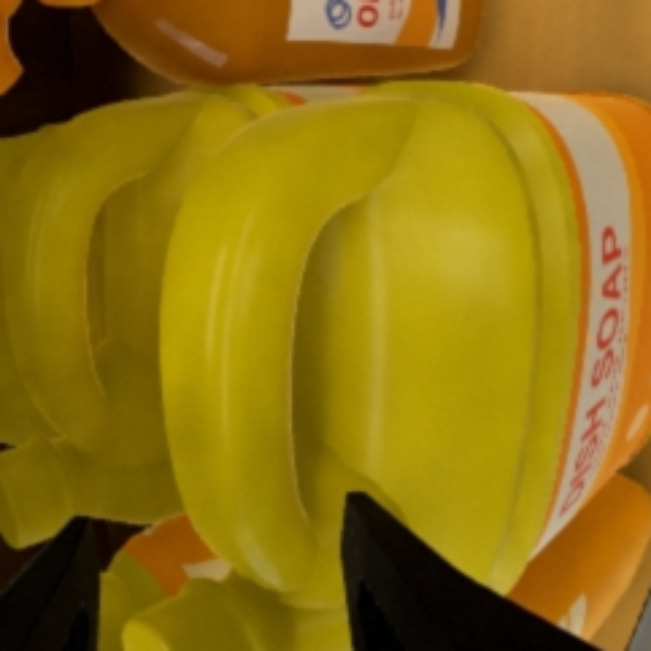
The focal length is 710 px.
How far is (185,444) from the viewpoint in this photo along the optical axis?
0.132 m

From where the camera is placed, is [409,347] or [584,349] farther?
[584,349]

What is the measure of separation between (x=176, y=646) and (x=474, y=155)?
116 millimetres

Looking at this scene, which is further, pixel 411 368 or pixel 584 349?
pixel 584 349

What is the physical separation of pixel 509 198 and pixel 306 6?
0.330 feet

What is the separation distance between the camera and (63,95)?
1.712 feet

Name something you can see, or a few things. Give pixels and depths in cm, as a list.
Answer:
- yellow dish soap jug [357, 233]: 13.8 cm

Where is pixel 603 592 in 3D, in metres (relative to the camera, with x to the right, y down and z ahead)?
(0.102, 0.095, 0.230)

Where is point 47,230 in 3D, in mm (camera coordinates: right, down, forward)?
(-70, -24, 168)

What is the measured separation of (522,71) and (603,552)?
7.37 inches

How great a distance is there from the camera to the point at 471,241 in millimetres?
138

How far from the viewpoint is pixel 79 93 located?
52.0cm

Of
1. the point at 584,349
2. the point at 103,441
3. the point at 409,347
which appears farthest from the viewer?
the point at 103,441

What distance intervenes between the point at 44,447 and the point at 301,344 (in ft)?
0.328

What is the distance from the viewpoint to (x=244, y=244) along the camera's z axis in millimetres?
116

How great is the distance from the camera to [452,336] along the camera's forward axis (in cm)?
14.2

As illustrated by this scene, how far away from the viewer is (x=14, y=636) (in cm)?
6.8

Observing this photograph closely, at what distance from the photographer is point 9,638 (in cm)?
6.7
